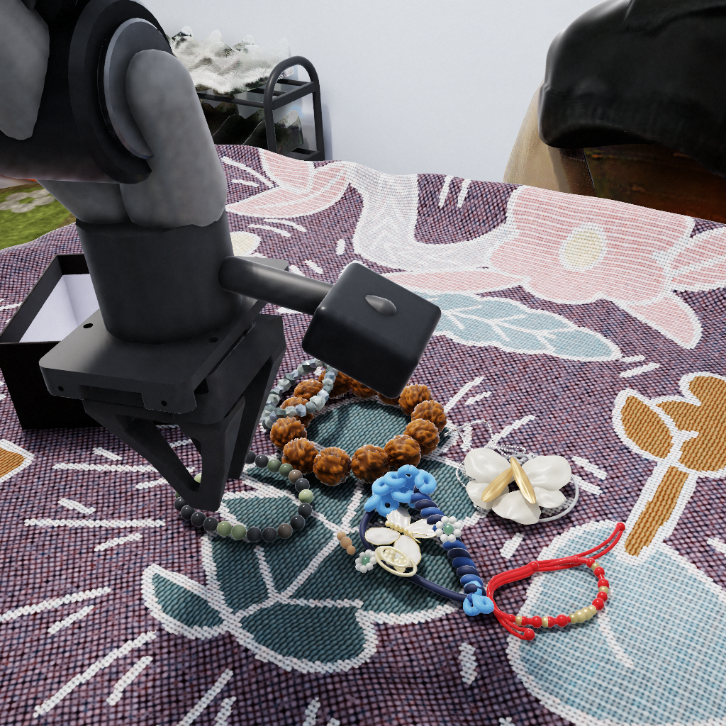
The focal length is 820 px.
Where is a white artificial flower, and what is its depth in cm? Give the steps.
Location: (491, 468)
Edges: (468, 482), (561, 492)
Size in pixels = √((561 - 468)² + (492 - 482)²) = 94 px
Physical size ≈ 4.8 cm
Distance from the camera = focal length × physical size / size in pixels = 820 × 4.8 / 94 = 41.9 cm
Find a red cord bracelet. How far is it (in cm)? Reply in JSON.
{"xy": [519, 620], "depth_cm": 36.0}
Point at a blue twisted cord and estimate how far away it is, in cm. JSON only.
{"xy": [413, 494], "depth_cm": 41.2}
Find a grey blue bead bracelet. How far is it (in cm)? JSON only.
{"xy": [327, 382], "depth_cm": 47.8}
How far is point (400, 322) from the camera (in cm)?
30.3
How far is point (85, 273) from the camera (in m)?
0.562
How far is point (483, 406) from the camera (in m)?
0.497
